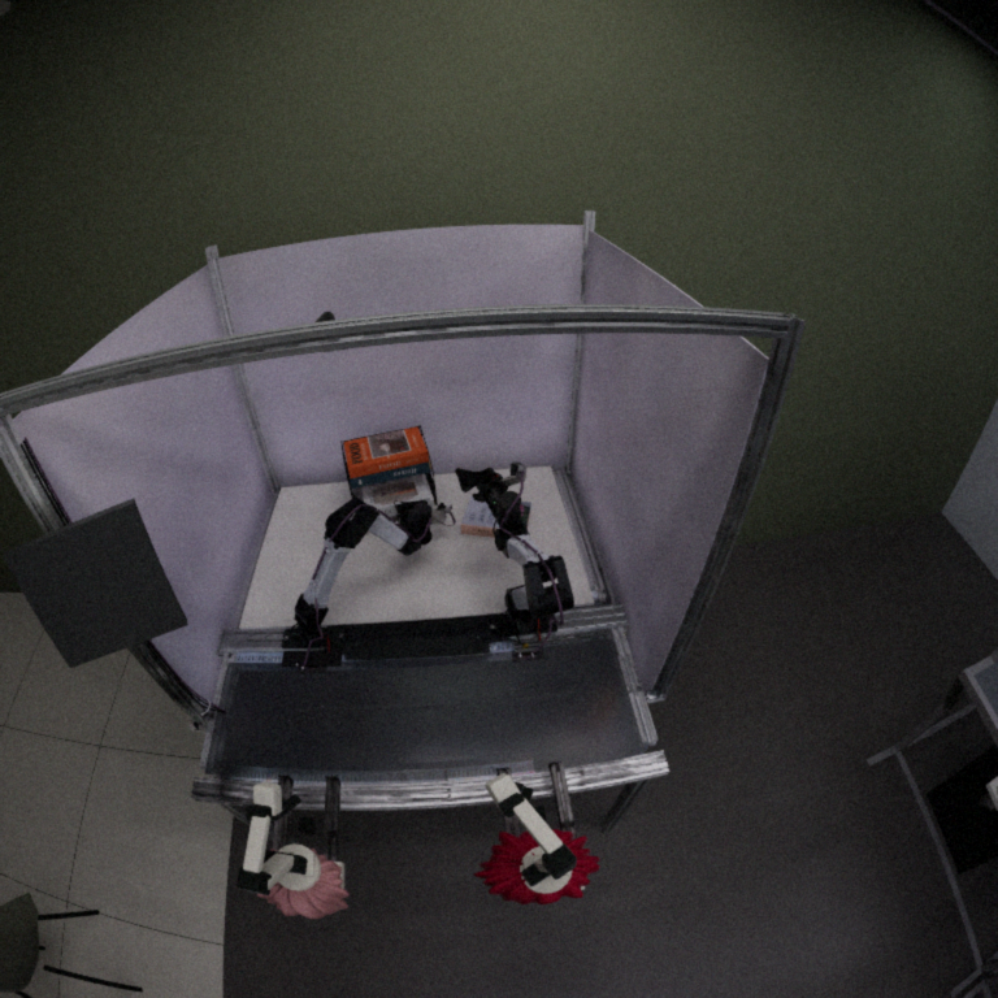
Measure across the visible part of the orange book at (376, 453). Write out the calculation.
True size: about 27.1 cm
Edges: (346, 460), (424, 443)
Size in the image = sqrt((424 - 346)^2 + (460 - 443)^2) = 80 px
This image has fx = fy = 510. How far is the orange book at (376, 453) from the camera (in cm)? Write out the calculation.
Depth = focal length * true size / size in the image = 510 * 27.1 / 80 = 172.8 cm
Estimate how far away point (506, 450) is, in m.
2.02
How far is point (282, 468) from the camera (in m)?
1.95
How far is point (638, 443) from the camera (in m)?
1.26
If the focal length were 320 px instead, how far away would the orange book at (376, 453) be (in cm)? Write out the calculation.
Depth = focal length * true size / size in the image = 320 * 27.1 / 80 = 108.4 cm
